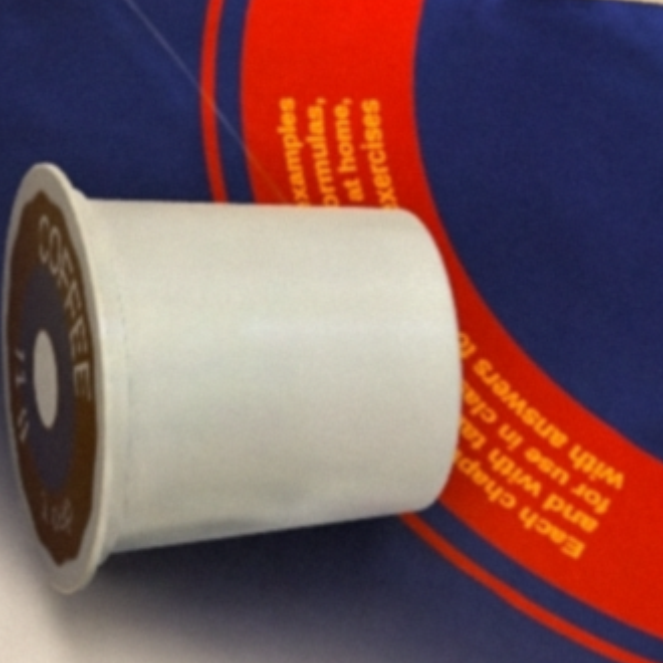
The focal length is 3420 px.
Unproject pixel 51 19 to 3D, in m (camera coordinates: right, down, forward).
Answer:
(-0.037, -0.042, 0.458)

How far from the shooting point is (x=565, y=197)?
1.486 ft

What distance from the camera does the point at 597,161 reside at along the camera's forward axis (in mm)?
456

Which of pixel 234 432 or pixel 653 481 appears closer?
pixel 234 432

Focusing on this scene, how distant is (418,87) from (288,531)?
0.221 feet

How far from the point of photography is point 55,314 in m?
0.398

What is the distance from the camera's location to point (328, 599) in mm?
424

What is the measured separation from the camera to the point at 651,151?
45.7 centimetres

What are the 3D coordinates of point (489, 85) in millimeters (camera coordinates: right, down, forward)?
(21, -33, 459)

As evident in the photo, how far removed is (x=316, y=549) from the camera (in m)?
0.427

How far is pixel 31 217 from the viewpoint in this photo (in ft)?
1.341

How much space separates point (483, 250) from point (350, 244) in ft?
0.159

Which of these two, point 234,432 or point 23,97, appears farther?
point 23,97

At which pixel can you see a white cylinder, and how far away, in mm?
[222, 312], 392 mm

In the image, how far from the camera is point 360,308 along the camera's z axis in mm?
398

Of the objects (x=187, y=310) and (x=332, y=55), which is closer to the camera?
(x=187, y=310)

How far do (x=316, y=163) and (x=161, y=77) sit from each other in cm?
2.4

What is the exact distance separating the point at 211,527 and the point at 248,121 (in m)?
0.073
